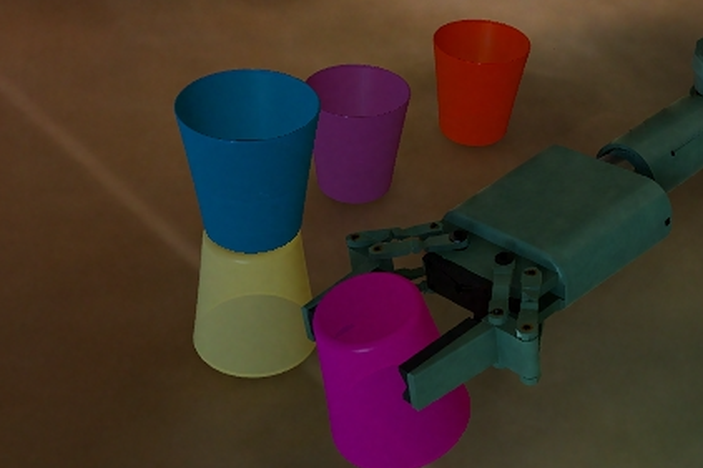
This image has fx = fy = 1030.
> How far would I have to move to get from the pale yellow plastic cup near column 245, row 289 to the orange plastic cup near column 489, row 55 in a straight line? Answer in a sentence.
That's roughly 36.3 cm.
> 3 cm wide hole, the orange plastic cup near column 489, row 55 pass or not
Nope
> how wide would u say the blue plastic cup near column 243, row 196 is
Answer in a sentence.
It's about 6.5 cm across.
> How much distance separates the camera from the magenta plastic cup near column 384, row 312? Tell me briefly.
Looks like 50.9 cm.
